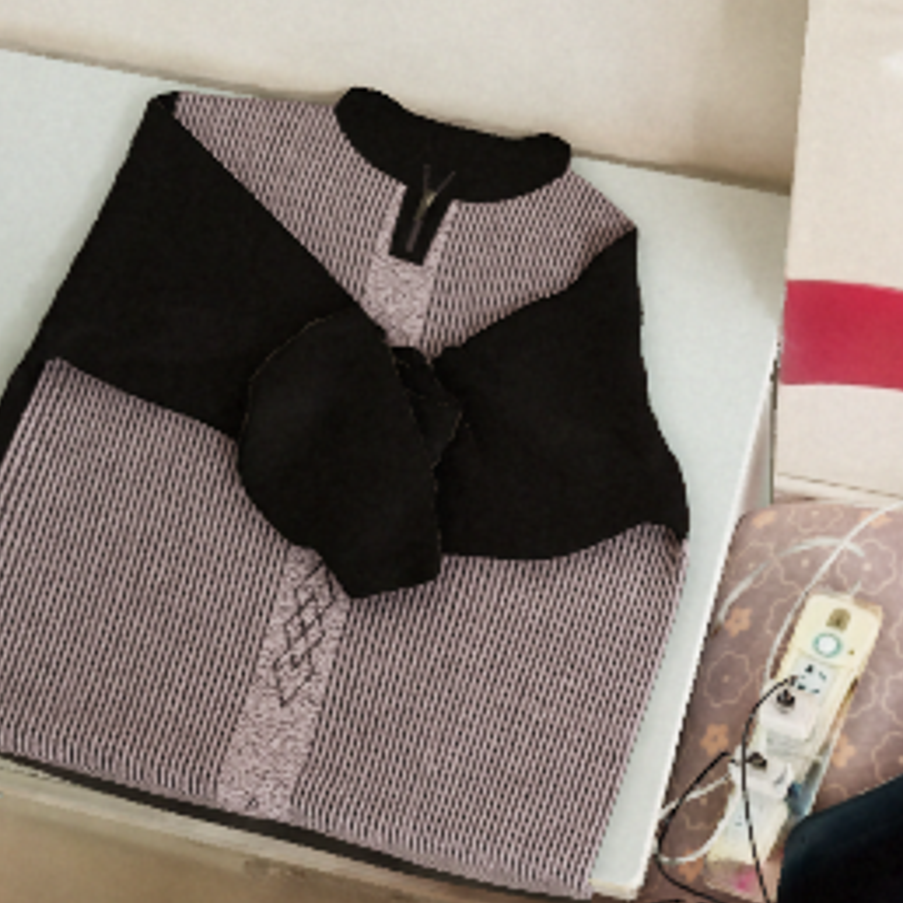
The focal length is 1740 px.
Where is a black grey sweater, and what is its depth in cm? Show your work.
Location: (330, 547)
Endpoints: (227, 827), (438, 122)
Span in pixels = √((438 − 227)² + (827 − 122)²) = 736 px
Physical span ≈ 51.9 cm
Distance from the camera = focal length × physical span ÷ span in pixels = 1740 × 51.9 ÷ 736 = 122.7 cm
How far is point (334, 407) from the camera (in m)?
1.164
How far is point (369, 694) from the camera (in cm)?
112.6
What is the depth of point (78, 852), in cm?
182.9
